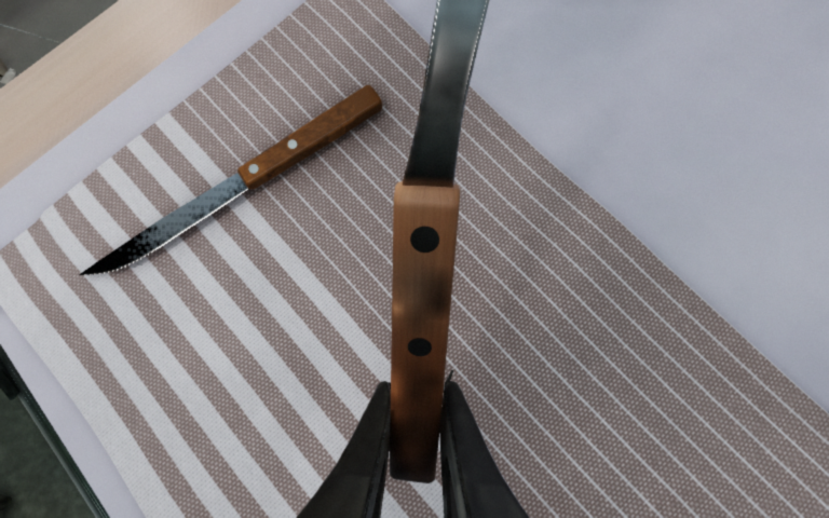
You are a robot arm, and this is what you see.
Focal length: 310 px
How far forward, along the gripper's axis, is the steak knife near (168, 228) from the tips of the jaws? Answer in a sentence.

The approach-axis offset between the TCP and the steak knife near (168, 228) is 98 mm.

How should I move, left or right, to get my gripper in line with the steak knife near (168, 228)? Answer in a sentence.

The steak knife near (168, 228) lies to the gripper's left.

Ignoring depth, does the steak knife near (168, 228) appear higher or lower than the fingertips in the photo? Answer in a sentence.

The steak knife near (168, 228) is higher in the photo.

